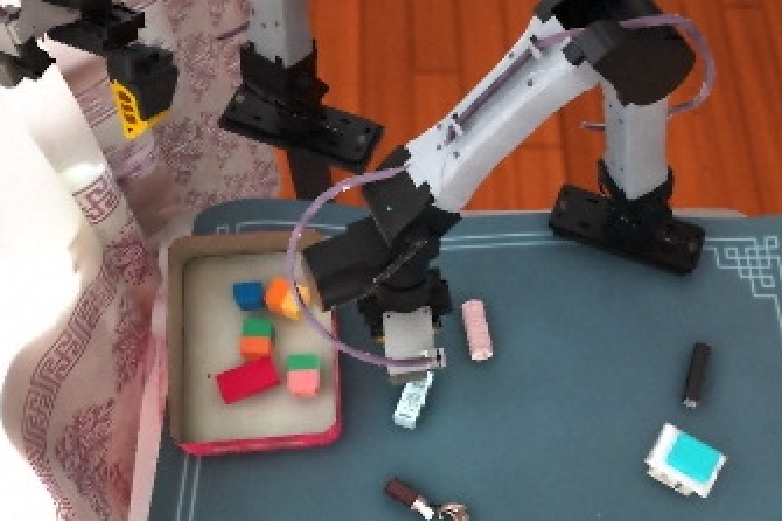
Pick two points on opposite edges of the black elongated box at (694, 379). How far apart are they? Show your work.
Actual size ≈ 8.3 cm
Edges: (689, 406), (703, 343)
Size in pixels = sqrt((703 - 689)^2 + (406 - 343)^2) = 65 px
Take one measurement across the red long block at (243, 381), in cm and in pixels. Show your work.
Actual size ≈ 6.6 cm
Edges: (219, 391), (275, 369)
Size in pixels = sqrt((275 - 219)^2 + (391 - 369)^2) = 60 px
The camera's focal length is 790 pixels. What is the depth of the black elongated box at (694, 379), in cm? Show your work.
Distance from the camera = focal length * actual size / size in pixels = 790 * 8.3 / 65 = 100.9 cm
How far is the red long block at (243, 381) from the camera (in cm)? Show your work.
Distance from the camera = focal length * actual size / size in pixels = 790 * 6.6 / 60 = 86.9 cm
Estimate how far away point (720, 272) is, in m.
1.047
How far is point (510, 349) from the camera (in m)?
0.985
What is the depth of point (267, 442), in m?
0.878
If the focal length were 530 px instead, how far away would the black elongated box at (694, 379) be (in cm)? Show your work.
Distance from the camera = focal length * actual size / size in pixels = 530 * 8.3 / 65 = 67.7 cm
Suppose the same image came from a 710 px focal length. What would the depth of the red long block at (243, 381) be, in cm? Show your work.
Distance from the camera = focal length * actual size / size in pixels = 710 * 6.6 / 60 = 78.1 cm
